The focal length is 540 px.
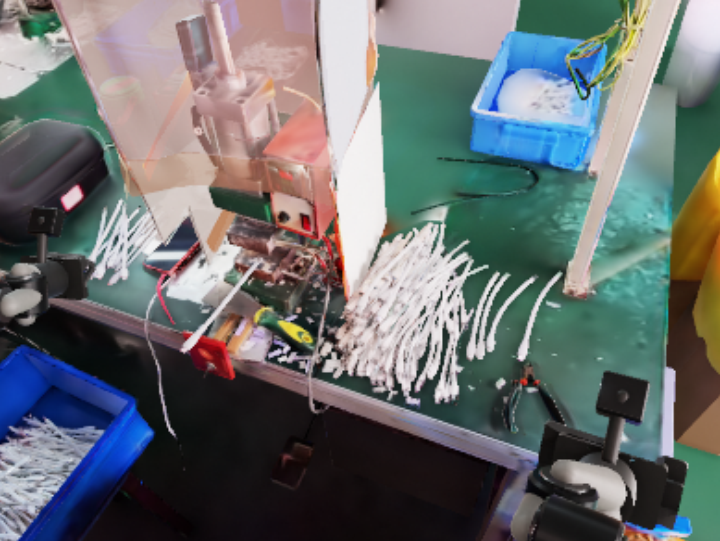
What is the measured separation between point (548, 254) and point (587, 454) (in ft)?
1.61

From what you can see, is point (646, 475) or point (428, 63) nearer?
point (646, 475)

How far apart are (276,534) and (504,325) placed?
89.1cm

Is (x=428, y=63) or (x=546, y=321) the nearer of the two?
(x=546, y=321)

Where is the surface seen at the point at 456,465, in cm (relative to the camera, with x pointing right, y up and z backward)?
(21.2, -43.1, -119.1)

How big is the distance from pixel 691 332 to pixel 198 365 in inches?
49.12

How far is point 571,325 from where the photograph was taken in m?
0.88

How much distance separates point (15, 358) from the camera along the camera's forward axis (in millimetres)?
1045

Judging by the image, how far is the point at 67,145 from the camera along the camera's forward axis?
107.6 centimetres

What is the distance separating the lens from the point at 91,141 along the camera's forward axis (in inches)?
43.35

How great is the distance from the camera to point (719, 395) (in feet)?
4.28

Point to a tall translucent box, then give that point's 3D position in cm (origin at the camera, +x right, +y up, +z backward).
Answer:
(189,125), at (-20.4, 17.4, -65.1)

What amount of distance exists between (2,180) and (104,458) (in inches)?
21.42

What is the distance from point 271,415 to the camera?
5.243 feet

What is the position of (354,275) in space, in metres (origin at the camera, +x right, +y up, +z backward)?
(-0.009, -0.008, -0.880)

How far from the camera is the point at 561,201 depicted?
1.07 metres

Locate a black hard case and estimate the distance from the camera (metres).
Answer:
[8, 191], 0.983 metres

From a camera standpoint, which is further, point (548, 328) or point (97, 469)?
point (97, 469)

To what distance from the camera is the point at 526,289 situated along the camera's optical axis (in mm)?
926
